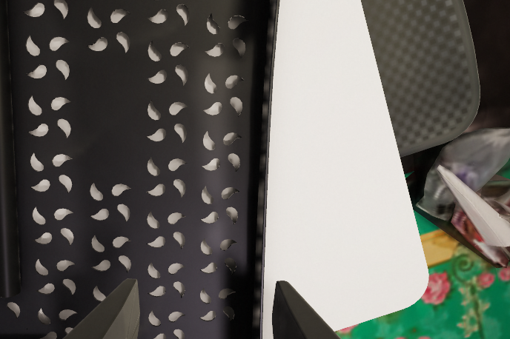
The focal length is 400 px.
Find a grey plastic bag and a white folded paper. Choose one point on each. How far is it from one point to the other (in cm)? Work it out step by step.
Grey plastic bag: pixel (492, 151), depth ≈ 80.2 cm
White folded paper: pixel (499, 235), depth ≈ 88.8 cm
Difference across the image ≈ 19.3 cm
Depth difference = 88.8 − 80.2 = 8.6 cm
Total distance = √(difference across the image² + depth difference²) = √(19.3² + 8.6²) = 21.1 cm
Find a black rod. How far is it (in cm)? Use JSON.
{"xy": [1, 200], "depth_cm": 23.3}
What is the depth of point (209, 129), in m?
0.244
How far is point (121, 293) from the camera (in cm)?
9.4
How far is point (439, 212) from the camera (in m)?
0.939
